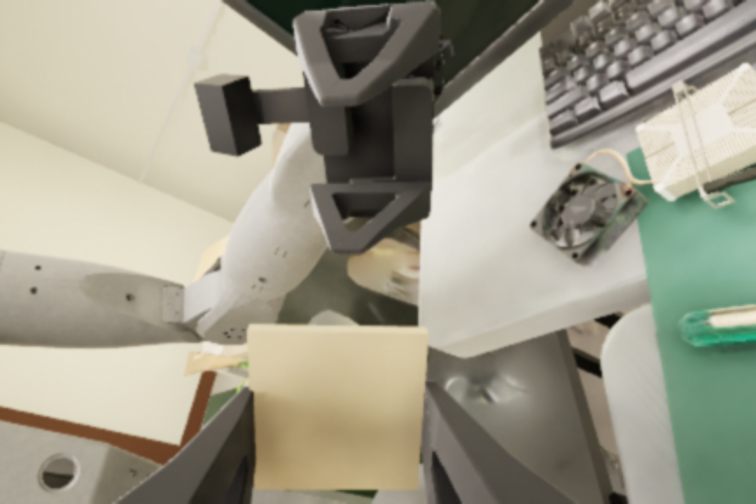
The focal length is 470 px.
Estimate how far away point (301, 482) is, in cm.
11.1
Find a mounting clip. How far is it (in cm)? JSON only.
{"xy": [679, 86], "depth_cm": 35.8}
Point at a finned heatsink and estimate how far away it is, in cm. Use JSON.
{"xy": [739, 140], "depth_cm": 30.9}
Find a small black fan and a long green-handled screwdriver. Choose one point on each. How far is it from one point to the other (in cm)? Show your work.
Small black fan: pixel (573, 230), depth ~ 41.0 cm
Long green-handled screwdriver: pixel (707, 328), depth ~ 28.7 cm
Difference in the image plane ~ 6.9 cm
Depth difference = 41.0 - 28.7 = 12.3 cm
Distance = sqrt(difference in the image plane**2 + depth difference**2) = sqrt(6.9**2 + 12.3**2) = 14.1 cm
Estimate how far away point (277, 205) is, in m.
0.45
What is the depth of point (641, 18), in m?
0.41
